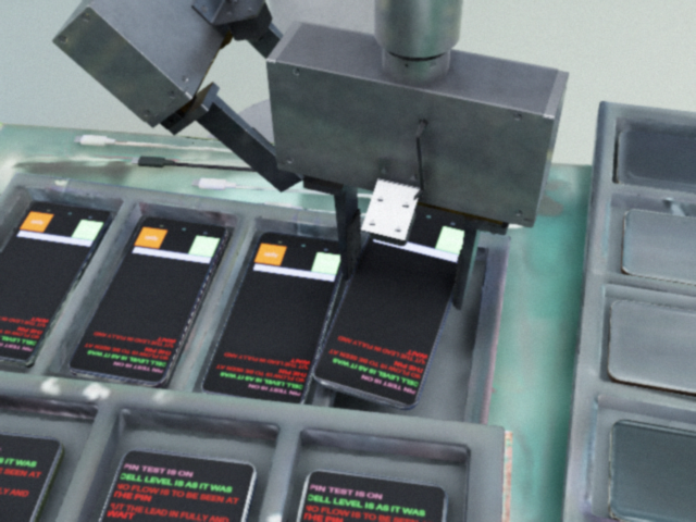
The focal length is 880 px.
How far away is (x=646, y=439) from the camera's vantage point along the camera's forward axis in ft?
1.865

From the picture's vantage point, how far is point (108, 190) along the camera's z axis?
0.734 m

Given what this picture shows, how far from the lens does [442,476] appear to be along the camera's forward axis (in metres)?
0.459

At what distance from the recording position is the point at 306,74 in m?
0.494

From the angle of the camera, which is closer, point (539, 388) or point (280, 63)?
point (280, 63)

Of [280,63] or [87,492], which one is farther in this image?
[280,63]

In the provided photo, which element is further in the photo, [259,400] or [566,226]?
[566,226]

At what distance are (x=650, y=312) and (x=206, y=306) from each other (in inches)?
12.82

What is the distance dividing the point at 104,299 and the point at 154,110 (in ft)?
0.551

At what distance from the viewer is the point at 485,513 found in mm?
427

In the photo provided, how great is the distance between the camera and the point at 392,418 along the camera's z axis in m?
0.465

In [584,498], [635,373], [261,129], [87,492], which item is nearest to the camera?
[87,492]

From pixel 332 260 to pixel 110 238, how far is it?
0.584ft

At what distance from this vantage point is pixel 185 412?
0.472 metres

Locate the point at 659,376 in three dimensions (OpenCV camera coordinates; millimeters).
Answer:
(214, 79, 601)

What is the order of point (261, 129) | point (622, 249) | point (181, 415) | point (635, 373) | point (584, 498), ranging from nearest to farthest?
point (181, 415), point (584, 498), point (635, 373), point (622, 249), point (261, 129)

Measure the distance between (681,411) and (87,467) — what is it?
0.376m

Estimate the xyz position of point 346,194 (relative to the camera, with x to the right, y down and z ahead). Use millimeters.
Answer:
(-1, -43, 569)

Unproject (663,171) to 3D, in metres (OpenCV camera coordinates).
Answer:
(0.267, -0.076, 0.739)

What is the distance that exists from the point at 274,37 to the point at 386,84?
0.218 metres

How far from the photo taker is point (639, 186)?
2.391ft

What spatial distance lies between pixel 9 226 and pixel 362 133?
14.22 inches

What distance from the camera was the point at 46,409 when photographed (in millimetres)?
489
